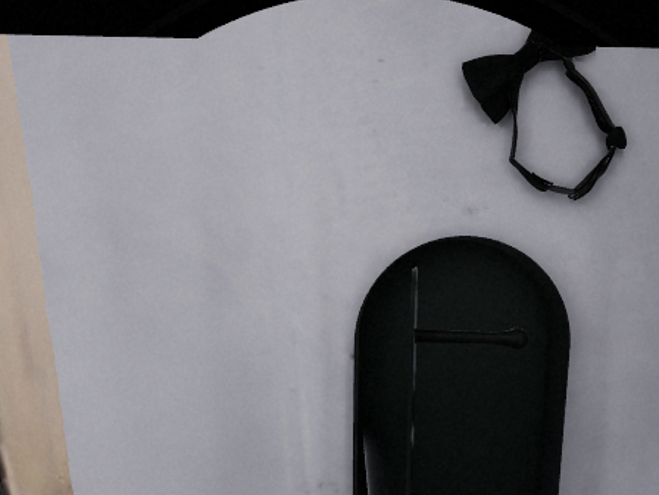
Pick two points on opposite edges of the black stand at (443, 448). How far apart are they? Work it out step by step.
Physical span ~ 16.3 cm
Edges: (353, 442), (561, 456)
Apparent span = sqrt((561 - 353)**2 + (456 - 442)**2) = 208 px
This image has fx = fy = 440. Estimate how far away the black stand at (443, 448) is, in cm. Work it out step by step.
Distance from the camera = focal length * physical span / apparent span = 440 * 16.3 / 208 = 34.5 cm
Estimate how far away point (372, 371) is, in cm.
35.2
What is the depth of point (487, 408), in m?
0.355
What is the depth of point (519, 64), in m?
0.309
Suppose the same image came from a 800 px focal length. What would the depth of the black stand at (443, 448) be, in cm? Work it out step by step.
Distance from the camera = focal length * physical span / apparent span = 800 * 16.3 / 208 = 62.7 cm
